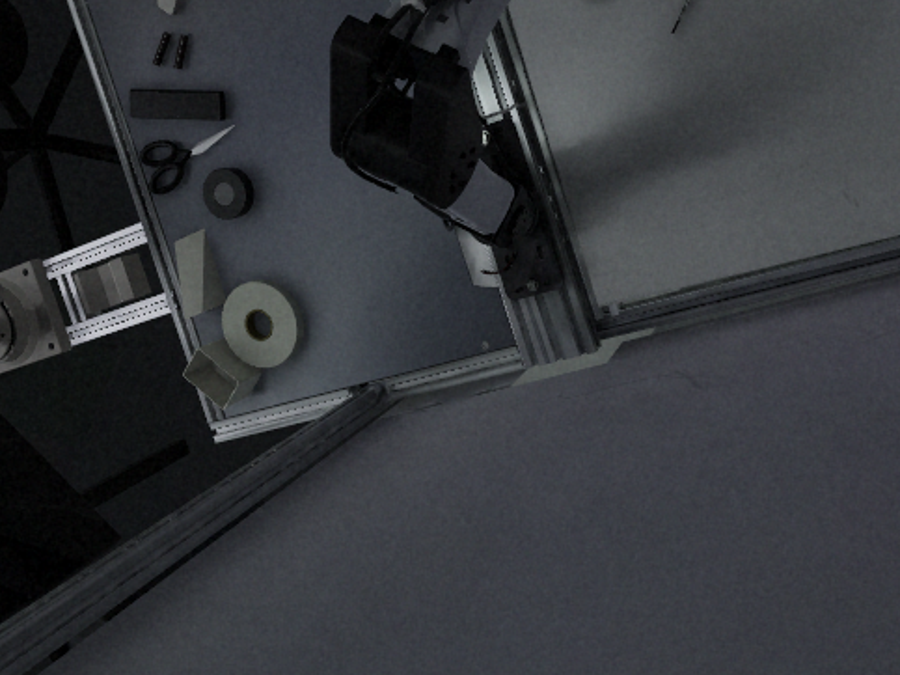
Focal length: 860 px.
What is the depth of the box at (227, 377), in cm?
109.3
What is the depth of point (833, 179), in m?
0.878
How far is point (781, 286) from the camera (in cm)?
92.8
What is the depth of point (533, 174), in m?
0.974
